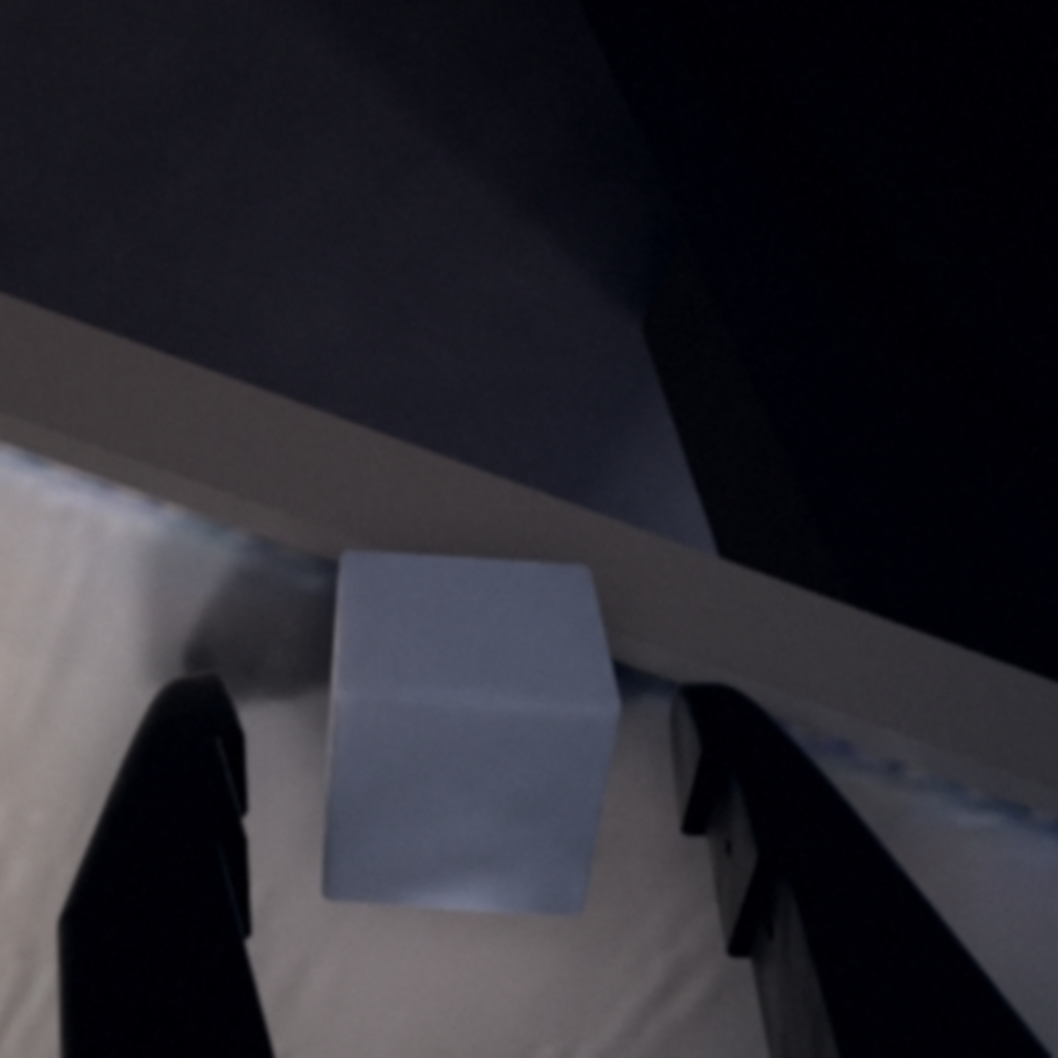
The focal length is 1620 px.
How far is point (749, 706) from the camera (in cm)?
12.4
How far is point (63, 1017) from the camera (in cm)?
10.3
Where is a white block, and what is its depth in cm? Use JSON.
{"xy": [466, 742], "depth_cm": 11.2}
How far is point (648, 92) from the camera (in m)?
0.648
